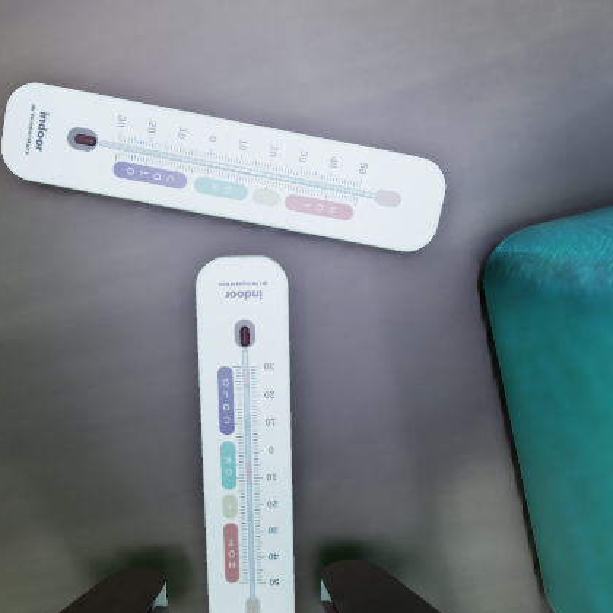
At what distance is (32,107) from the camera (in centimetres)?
15.2

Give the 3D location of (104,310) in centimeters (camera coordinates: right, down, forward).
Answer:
(-7.1, 0.1, 17.2)

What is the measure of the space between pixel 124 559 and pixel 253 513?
54 mm

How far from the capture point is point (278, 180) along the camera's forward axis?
162 millimetres

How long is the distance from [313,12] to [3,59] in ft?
0.34

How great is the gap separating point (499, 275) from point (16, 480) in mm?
181

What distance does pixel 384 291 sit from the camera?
0.18 metres

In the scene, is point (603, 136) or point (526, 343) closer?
point (526, 343)

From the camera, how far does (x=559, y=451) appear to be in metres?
0.15

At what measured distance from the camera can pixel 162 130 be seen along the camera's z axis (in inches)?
6.17

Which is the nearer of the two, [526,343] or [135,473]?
[526,343]

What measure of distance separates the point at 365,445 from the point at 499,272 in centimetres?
7.6

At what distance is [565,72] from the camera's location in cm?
17.4

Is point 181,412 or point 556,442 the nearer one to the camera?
point 556,442

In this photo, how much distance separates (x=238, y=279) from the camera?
6.54 inches

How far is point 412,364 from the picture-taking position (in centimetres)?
18.5

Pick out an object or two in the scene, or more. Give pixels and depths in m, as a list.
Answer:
- white thermometer [231,374]: 0.170 m

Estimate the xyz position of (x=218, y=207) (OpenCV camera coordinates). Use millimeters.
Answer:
(-29, -32, 162)
